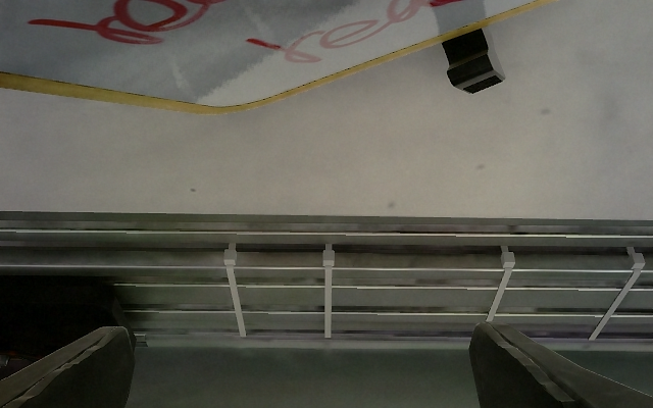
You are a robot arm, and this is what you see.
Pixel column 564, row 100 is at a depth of 25.7 centimeters.
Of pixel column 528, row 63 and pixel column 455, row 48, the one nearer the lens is pixel column 455, row 48.
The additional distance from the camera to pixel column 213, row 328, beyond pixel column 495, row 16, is 22.9 centimeters.
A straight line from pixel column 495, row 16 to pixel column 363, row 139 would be 8.9 centimeters long.
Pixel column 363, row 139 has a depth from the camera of 27.5 centimeters.
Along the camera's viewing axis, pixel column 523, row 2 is 19.2 centimeters out.
